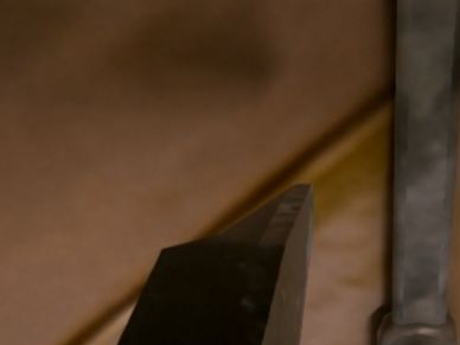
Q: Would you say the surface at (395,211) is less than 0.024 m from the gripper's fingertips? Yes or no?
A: no
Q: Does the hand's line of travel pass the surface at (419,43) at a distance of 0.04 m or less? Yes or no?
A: yes
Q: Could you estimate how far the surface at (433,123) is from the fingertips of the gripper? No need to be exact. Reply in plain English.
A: Straight-line range from the fingertips to the surface at (433,123): 0.03 m.
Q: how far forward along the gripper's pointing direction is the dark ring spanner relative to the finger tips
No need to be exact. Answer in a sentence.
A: In the gripper's forward direction, the gap from the tips to the dark ring spanner measures 0.03 m.
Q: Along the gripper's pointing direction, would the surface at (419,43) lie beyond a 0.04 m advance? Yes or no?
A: no
